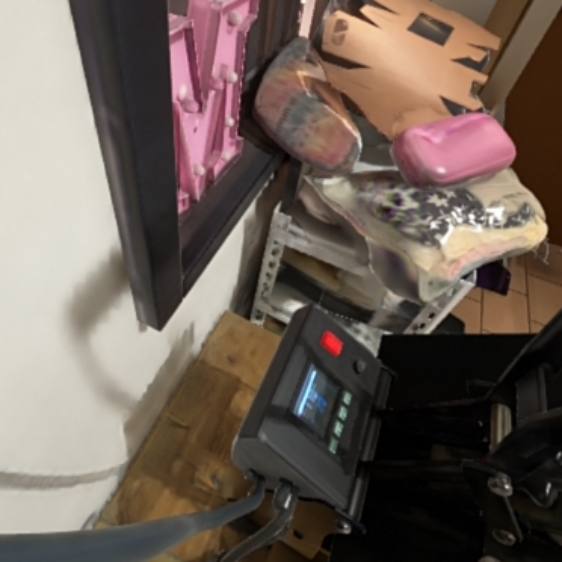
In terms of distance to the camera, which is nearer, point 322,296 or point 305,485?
point 305,485

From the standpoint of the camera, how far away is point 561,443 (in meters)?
0.26

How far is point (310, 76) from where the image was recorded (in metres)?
0.58

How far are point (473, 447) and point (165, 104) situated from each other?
15.81 inches

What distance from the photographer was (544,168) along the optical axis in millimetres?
1906

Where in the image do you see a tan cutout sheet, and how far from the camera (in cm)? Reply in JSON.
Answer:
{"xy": [385, 97], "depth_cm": 54.9}

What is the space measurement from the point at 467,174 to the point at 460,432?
11.67 inches

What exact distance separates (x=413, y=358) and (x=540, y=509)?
0.21 m

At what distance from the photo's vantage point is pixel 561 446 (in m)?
0.26

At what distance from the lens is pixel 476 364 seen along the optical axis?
511 millimetres

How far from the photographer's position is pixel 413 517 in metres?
0.44

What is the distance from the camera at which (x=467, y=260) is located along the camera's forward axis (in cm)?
51.1

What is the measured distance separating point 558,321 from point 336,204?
1.141 ft

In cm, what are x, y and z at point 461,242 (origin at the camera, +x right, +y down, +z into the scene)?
(20.9, -5.4, 50.2)

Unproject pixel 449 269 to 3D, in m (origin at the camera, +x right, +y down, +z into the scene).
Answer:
(0.196, -0.022, 0.508)

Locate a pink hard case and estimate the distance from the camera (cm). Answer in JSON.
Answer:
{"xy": [466, 151], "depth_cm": 50.7}

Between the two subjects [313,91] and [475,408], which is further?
[313,91]

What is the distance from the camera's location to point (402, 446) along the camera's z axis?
1.540 ft

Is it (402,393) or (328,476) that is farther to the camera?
(402,393)
